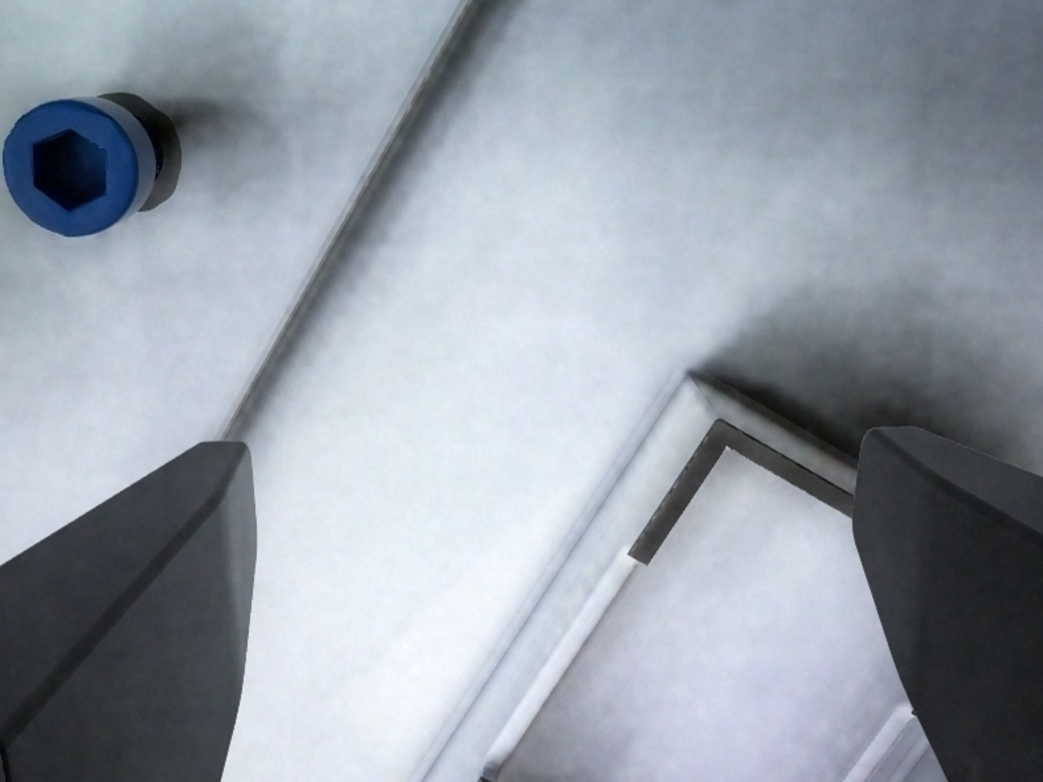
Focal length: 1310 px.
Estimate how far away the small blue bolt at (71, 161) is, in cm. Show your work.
Actual size ≈ 1.4 cm
Opposite edges: (13, 126), (142, 203)
Size in the image = √((142 − 13)² + (203 − 126)²) = 150 px
Distance from the camera = focal length × actual size / size in the image = 1310 × 1.4 / 150 = 12.2 cm
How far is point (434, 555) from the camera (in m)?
0.16
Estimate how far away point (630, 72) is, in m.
0.15
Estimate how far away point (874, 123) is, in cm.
14.8
